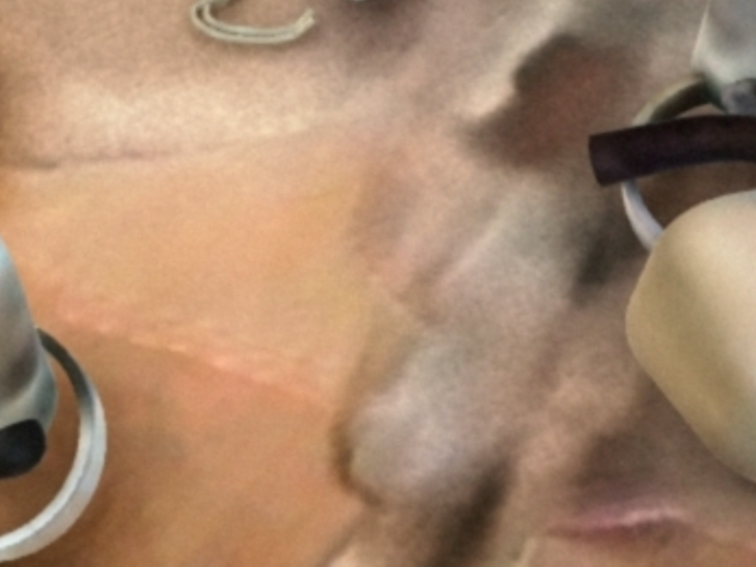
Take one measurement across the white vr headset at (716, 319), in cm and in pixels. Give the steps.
True size ≈ 10.2 cm
Opposite edges: (716, 113), (716, 456)
Size in pixels = 456 − 113 = 343 px
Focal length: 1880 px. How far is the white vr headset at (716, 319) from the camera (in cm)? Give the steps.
Depth = focal length × true size / size in pixels = 1880 × 10.2 / 343 = 55.9 cm
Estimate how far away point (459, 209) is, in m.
0.646
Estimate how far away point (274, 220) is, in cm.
64.8
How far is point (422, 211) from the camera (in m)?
0.646
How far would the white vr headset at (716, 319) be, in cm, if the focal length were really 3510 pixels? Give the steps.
Depth = focal length × true size / size in pixels = 3510 × 10.2 / 343 = 104.4 cm
